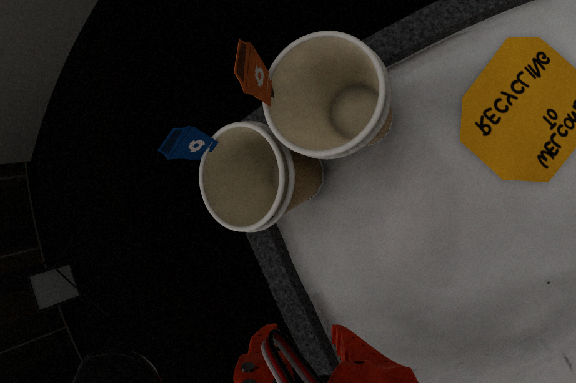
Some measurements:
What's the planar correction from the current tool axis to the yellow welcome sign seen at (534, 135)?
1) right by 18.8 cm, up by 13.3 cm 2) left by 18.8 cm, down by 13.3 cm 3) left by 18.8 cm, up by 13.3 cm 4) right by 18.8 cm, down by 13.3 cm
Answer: 1)
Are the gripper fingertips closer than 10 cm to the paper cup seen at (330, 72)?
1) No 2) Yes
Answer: 1)
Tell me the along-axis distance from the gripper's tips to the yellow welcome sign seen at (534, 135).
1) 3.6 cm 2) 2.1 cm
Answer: 1)
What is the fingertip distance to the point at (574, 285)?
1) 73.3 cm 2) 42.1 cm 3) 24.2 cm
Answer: 3)
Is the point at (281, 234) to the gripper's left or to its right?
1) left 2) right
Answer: 1)
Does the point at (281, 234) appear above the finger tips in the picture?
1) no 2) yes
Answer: 2)
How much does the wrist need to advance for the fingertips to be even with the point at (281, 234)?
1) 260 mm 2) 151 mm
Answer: 2)
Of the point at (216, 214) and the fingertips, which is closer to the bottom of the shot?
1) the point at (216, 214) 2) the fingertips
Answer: 2)
